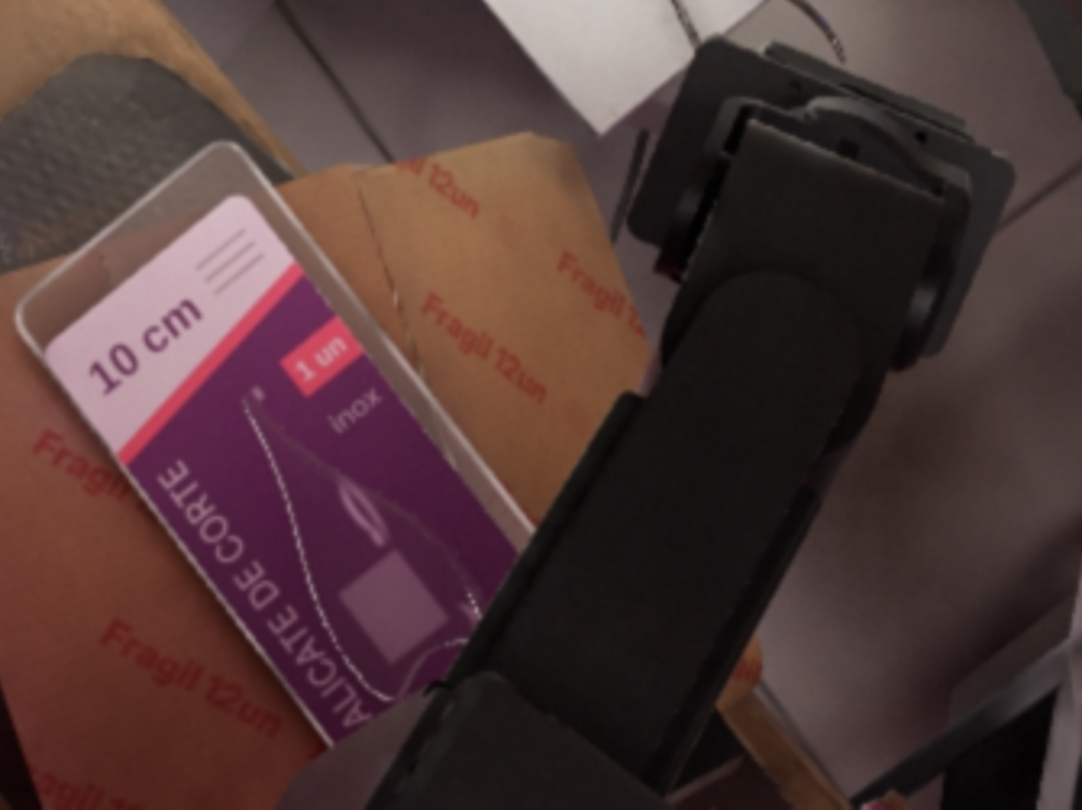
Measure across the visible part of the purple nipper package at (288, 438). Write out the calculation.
Physical size ≈ 9.5 cm
Opposite edges: (168, 531), (400, 354)
Apparent size = √((400 − 168)² + (531 − 354)²) = 292 px
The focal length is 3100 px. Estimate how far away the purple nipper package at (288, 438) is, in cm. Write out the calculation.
Distance = focal length × physical size ÷ apparent size = 3100 × 9.5 ÷ 292 = 100.9 cm
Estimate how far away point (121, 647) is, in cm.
101.4
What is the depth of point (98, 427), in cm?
101.1
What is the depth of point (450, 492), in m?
1.00
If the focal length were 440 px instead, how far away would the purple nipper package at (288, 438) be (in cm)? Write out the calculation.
Distance = focal length × physical size ÷ apparent size = 440 × 9.5 ÷ 292 = 14.3 cm
